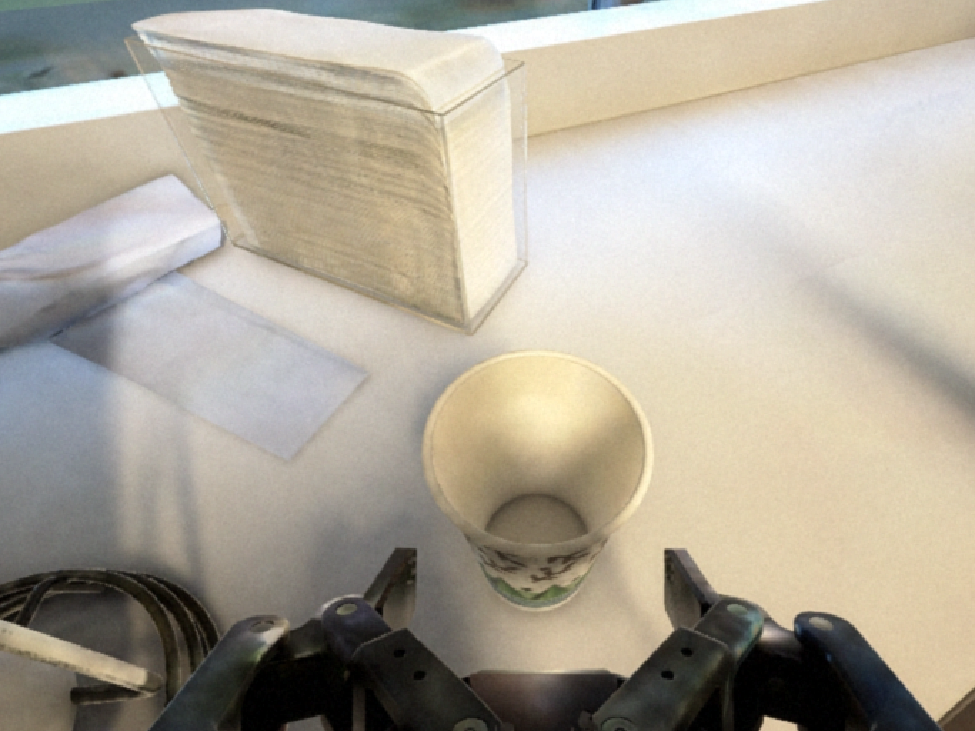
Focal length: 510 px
More than 0.2 m wide: is that true of the white patterned paper cup at x=528, y=514? Answer: no
